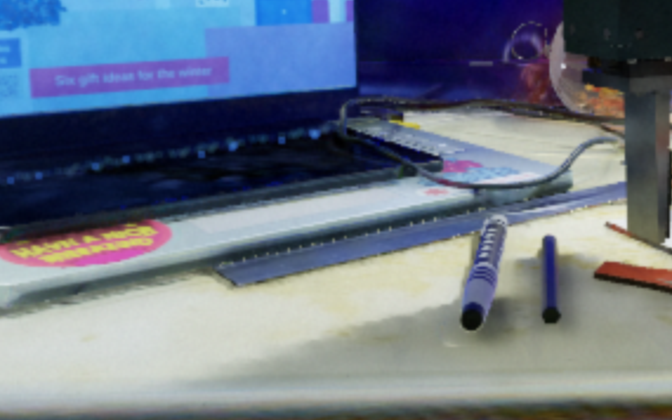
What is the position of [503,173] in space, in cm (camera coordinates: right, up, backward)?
(9.6, 2.1, -56.2)

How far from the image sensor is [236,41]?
68.6 cm

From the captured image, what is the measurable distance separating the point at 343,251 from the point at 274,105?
26.7cm

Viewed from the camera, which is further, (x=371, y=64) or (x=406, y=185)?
(x=371, y=64)

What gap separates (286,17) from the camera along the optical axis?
0.70 m

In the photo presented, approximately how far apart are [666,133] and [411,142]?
249 millimetres

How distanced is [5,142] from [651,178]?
392 mm

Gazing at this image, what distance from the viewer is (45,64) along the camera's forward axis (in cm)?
62.3

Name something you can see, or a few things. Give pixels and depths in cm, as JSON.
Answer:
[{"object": "metal ruler", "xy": [328, 258], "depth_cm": 45.6}, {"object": "black tablet", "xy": [116, 180], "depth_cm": 53.3}]

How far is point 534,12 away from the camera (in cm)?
79.9

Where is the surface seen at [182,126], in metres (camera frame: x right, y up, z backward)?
(-0.103, 0.057, -0.678)

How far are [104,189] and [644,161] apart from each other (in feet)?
0.88

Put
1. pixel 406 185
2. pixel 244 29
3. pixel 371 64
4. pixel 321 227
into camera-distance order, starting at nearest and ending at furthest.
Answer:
1. pixel 321 227
2. pixel 406 185
3. pixel 244 29
4. pixel 371 64

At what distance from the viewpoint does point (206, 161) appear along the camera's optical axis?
0.57 m

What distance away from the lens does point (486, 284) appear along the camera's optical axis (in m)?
0.39

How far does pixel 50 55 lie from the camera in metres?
0.62

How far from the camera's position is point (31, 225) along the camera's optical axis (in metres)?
0.46

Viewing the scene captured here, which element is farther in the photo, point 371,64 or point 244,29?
point 371,64
